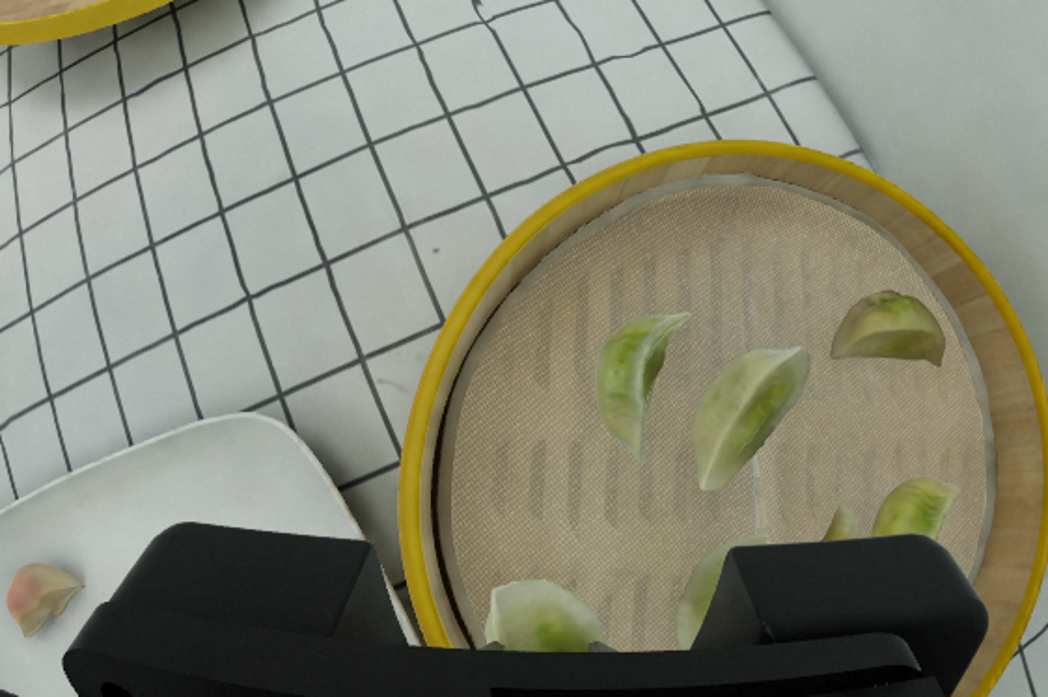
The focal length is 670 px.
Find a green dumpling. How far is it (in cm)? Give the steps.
Position in the image: (756, 403)
Edges: (697, 465), (787, 348)
Apparent size = √((787 - 697)² + (465 - 348)²) = 148 px
Physical size ≈ 5.4 cm
Distance = focal length × physical size / apparent size = 670 × 5.4 / 148 = 24.4 cm
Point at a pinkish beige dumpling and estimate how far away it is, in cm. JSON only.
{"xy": [30, 604], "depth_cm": 21.6}
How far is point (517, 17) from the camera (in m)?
0.323
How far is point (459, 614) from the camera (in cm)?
23.4
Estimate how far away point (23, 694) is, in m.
0.220
